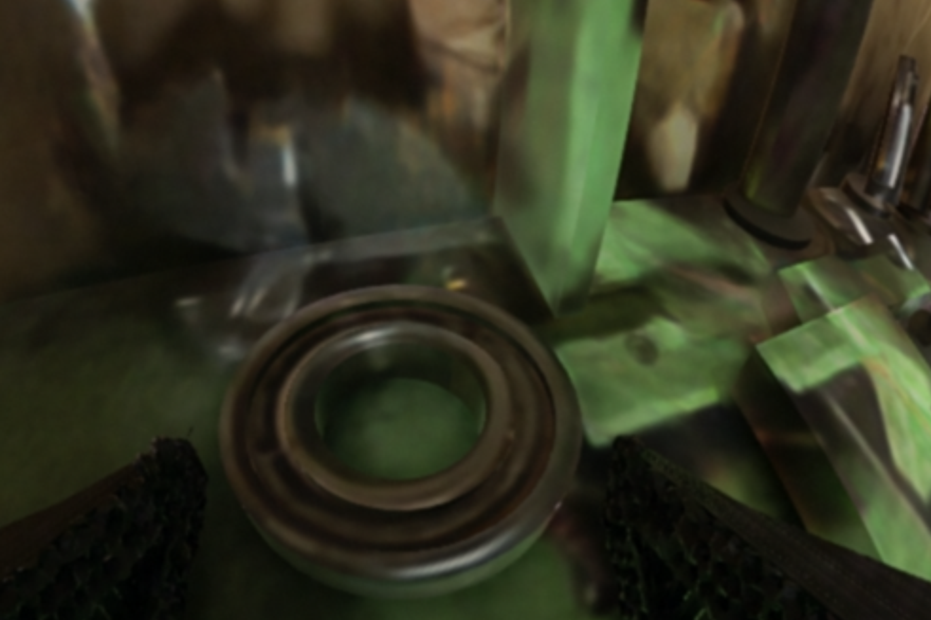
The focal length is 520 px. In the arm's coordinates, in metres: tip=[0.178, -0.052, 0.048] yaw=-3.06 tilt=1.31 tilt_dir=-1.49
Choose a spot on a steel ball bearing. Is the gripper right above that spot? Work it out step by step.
Steel ball bearing: pixel (533, 421)
Where the gripper would land: (401, 481)
Error right in the image ≈ 0.029 m
Error up in the image ≈ 0.016 m
Image right, in the arm's axes = (cos(yaw), sin(yaw)) = (cos(-3.06), sin(-3.06)) = (-0.997, -0.082)
Image up, in the arm's axes = (-sin(yaw), cos(yaw)) = (0.082, -0.997)
Move = error right × image right + error up × image up = 0.029 × (-0.997, -0.082) + 0.016 × (0.082, -0.997) = (-0.028, -0.018) m
Goal = tip + move = (0.178, -0.052) + (-0.028, -0.018) = (0.150, -0.070) m
Length of the move = √((-0.028)² + (-0.018)²) = 0.033 m
Lined up (within 0.02 m)? 0.033 ≥ 0.02, so no
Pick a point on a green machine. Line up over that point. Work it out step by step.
Green machine: pixel (554, 203)
Where the gripper would land: (401, 481)
Error right in the image ≈ 0.043 m
Error up in the image ≈ 0.075 m
Image right, in the arm's axes = (cos(yaw), sin(yaw)) = (cos(-3.06), sin(-3.06)) = (-0.997, -0.082)
Image up, in the arm's axes = (-sin(yaw), cos(yaw)) = (0.082, -0.997)
Move = error right × image right + error up × image up = 0.043 × (-0.997, -0.082) + 0.075 × (0.082, -0.997) = (-0.037, -0.078) m
Goal = tip + move = (0.178, -0.052) + (-0.037, -0.078) = (0.141, -0.130) m
Length of the move = √((-0.037)² + (-0.078)²) = 0.086 m
Already lined up (within 0.02 m)? 0.086 ≥ 0.02, so no
